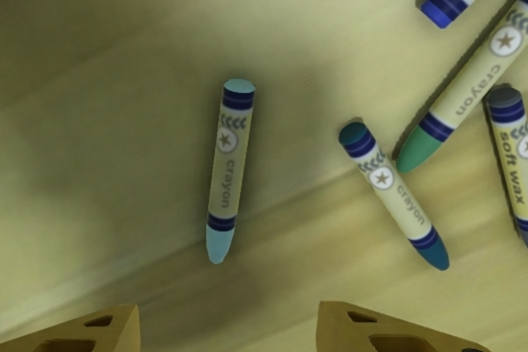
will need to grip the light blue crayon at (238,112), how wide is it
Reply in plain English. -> The width of the light blue crayon at (238,112) is 0.4 in.
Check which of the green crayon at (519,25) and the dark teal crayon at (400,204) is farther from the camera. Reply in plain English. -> Between the green crayon at (519,25) and the dark teal crayon at (400,204), the more distant from the lens is the dark teal crayon.
